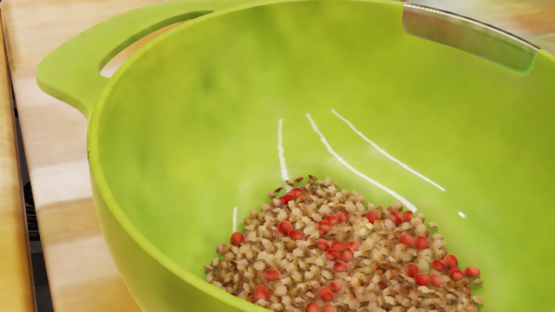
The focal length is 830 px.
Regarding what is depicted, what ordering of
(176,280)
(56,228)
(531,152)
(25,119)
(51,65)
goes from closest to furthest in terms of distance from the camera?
(176,280) → (51,65) → (531,152) → (56,228) → (25,119)

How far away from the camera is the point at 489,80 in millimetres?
348

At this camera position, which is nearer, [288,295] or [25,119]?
[288,295]

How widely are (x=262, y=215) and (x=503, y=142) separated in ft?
0.349

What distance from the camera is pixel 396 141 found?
373 mm

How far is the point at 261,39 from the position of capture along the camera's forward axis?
1.164ft

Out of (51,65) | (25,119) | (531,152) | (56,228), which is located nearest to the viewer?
(51,65)

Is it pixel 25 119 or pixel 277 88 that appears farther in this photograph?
pixel 25 119

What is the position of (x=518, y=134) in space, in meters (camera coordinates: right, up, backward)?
(0.100, 0.009, -0.343)

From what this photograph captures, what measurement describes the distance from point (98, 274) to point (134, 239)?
11.8 cm

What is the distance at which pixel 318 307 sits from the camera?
1.020 feet

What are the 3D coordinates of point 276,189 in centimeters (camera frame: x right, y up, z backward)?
(-0.1, -1.5, -36.3)

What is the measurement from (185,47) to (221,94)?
0.105 feet

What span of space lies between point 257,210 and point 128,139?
0.073 m

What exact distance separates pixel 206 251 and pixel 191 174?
34 mm

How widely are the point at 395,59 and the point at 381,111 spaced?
0.024 metres

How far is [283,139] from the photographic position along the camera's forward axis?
0.372m

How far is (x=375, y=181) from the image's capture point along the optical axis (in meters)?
0.372

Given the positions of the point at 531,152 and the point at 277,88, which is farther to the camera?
the point at 277,88

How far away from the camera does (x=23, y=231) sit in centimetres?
36.2

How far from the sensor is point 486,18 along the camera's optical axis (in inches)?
21.07

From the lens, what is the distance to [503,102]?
13.63 inches

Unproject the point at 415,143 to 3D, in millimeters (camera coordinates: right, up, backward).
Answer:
(62, 6, -370)
